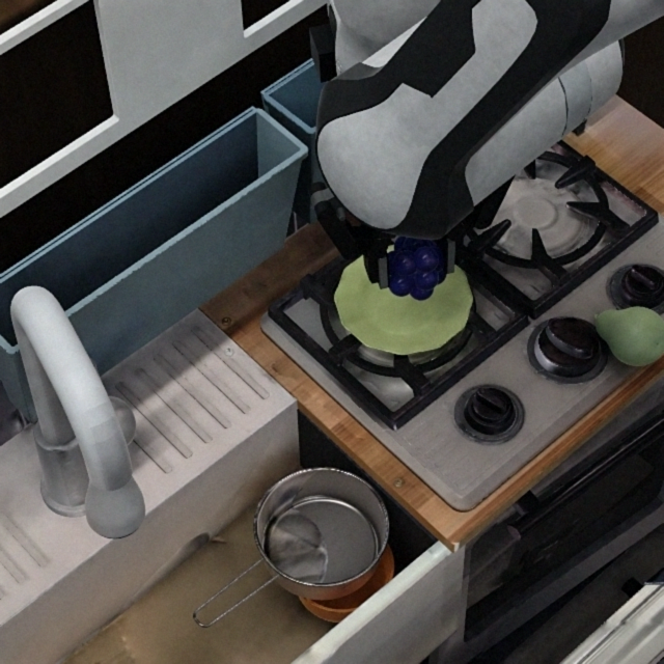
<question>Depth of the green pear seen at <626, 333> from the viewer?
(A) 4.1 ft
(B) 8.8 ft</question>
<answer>A</answer>
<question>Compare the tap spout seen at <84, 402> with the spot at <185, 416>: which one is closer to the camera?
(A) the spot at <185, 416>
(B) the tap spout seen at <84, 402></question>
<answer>B</answer>
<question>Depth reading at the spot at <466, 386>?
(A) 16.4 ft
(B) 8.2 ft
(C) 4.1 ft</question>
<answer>C</answer>
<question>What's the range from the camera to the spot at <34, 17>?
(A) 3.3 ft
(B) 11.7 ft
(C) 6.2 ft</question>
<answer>A</answer>
